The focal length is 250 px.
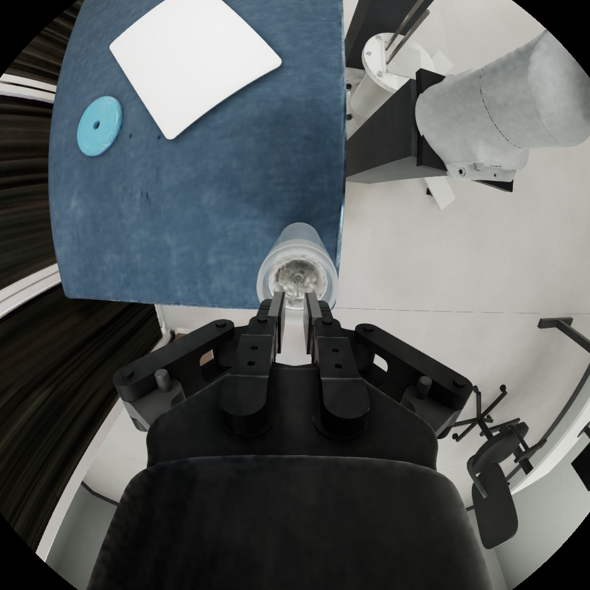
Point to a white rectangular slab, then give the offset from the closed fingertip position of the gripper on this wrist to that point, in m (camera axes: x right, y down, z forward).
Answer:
(177, 76), offset (-0.178, -0.342, 0.097)

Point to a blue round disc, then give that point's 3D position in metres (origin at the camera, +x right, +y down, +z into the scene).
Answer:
[112,118], at (-0.308, -0.298, 0.271)

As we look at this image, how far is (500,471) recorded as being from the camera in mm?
850

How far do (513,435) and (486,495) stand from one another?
17.16 inches

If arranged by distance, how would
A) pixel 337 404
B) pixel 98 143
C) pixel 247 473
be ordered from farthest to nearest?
pixel 98 143
pixel 337 404
pixel 247 473

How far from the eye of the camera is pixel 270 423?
0.197ft

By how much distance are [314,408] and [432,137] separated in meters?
0.382

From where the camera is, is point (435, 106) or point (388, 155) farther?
point (388, 155)

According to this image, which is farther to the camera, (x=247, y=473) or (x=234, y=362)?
(x=234, y=362)

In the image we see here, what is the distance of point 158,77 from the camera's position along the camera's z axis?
24.8 cm

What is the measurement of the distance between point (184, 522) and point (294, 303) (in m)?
0.196

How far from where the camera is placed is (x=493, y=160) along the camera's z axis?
0.224 meters

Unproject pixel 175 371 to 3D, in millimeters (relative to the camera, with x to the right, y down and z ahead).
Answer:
(-44, 28, 83)

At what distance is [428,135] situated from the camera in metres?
0.277

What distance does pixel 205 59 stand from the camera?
242 mm

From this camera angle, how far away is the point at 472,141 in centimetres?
21.6

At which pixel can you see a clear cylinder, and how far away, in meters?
[291, 239], 0.210 meters

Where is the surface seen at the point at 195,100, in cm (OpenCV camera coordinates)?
(-14.4, -28.3, 27.1)

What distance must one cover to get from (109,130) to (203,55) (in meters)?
0.198

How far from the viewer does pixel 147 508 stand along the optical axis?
20 millimetres
